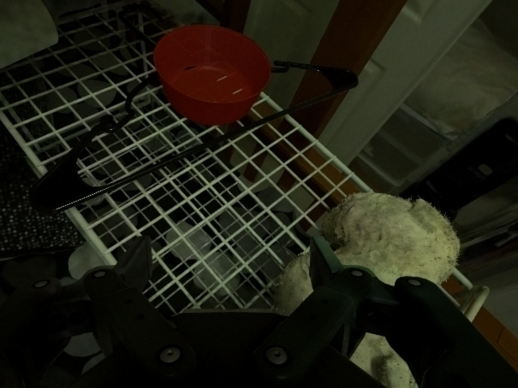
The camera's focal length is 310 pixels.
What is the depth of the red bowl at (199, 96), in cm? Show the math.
Real size ≈ 12.1 cm
Opposite edges: (160, 39), (254, 103)
Apparent size = √((254 − 160)² + (103 − 39)²) = 114 px
Depth = focal length × real size / apparent size = 310 × 12.1 / 114 = 32.9 cm
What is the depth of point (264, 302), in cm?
60.3
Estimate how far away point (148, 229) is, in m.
0.640
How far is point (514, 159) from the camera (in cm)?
146.6
